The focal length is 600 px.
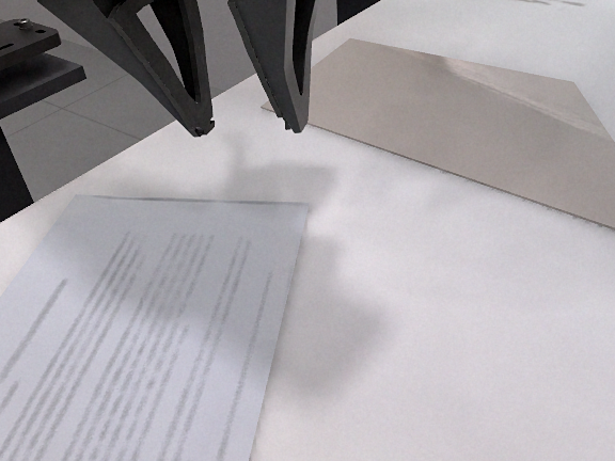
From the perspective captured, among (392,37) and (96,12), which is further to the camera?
(392,37)

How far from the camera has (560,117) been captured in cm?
40.8

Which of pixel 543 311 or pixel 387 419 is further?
pixel 543 311

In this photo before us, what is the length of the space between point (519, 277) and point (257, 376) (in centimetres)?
13.7

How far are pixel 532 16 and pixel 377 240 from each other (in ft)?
1.141

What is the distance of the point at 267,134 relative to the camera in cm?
42.1

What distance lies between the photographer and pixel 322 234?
1.095ft

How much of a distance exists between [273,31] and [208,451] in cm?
15.8

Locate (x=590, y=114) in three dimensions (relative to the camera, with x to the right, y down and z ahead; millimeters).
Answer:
(191, -78, 408)

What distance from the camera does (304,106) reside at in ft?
0.779

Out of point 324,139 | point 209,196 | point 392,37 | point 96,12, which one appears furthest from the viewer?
point 392,37

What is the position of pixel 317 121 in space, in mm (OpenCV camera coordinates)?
(7, -78, 427)

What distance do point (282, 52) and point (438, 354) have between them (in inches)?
5.78

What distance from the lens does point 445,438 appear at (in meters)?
0.234

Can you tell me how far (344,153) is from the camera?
39.7 centimetres

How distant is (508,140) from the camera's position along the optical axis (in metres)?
0.390

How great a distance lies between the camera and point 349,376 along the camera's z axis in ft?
0.850
